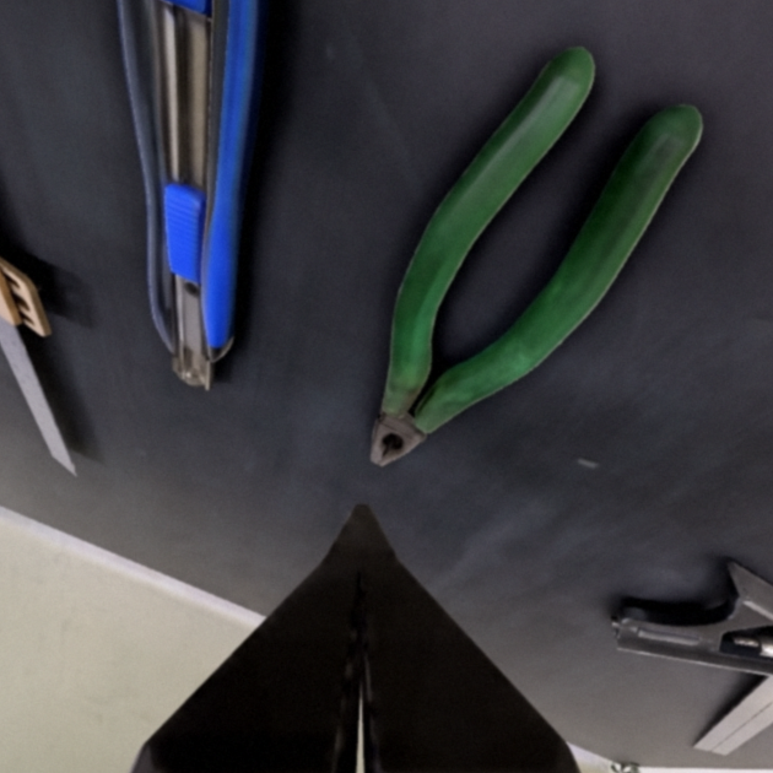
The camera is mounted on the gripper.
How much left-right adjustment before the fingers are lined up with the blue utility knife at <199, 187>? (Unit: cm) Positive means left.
5

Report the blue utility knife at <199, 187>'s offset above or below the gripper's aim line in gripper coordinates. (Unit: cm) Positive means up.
9

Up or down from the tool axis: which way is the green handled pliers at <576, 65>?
up

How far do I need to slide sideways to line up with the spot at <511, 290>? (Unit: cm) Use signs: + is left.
-5

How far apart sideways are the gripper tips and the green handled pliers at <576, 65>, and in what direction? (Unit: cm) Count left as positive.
-5

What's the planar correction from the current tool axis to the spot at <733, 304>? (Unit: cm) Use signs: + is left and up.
[-11, 6]

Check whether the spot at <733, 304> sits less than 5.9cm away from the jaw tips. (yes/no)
No

